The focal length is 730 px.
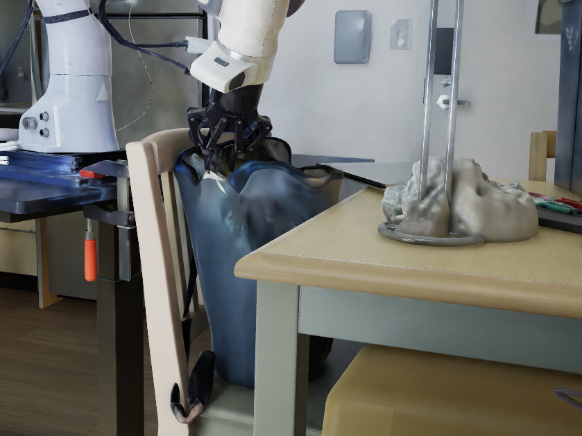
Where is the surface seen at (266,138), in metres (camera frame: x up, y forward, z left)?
(0.144, 1.321, 0.044)

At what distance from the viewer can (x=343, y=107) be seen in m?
3.057

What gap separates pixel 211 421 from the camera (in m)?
1.138

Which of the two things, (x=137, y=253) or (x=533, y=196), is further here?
(x=137, y=253)

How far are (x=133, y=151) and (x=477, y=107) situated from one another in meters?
2.074

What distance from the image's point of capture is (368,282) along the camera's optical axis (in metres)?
0.771

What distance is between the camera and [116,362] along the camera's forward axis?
1385 mm

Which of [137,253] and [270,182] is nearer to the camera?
[270,182]

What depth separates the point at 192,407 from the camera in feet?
3.576

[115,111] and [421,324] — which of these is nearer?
[421,324]

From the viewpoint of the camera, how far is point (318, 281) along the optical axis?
788 mm

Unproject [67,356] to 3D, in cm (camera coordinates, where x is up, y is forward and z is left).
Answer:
(-48.4, 253.5, 77.9)

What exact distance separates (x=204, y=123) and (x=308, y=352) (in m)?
0.506

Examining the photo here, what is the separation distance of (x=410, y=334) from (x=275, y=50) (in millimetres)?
476

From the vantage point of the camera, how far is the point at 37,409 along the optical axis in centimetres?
212.4

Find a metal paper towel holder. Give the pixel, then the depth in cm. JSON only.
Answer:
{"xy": [449, 150], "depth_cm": 91.3}

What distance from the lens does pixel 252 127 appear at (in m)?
1.425

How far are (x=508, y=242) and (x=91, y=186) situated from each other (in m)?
0.682
